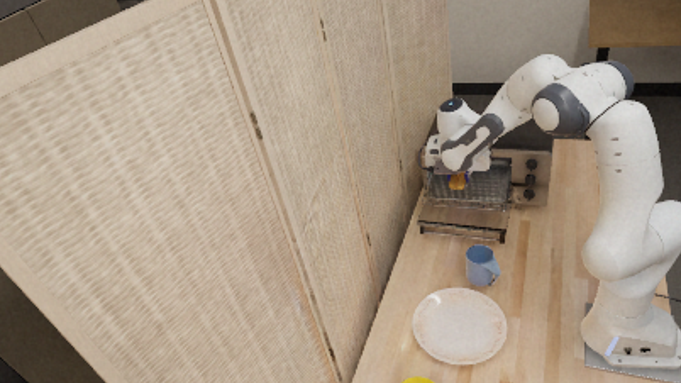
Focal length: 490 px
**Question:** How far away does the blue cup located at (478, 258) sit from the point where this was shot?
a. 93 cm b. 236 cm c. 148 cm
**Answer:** c.

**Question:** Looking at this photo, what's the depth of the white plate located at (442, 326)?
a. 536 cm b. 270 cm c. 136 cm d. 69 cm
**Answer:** c.

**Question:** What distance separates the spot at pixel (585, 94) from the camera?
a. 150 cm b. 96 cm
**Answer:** b.

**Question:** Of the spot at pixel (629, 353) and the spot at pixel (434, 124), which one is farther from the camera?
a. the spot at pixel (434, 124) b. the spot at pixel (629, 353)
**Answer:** a.

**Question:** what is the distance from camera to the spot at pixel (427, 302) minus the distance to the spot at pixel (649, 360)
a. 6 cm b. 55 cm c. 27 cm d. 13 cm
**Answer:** c.

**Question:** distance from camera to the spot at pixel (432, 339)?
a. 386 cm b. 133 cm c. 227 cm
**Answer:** b.

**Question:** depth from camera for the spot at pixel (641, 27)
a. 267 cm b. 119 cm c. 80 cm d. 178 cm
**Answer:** a.

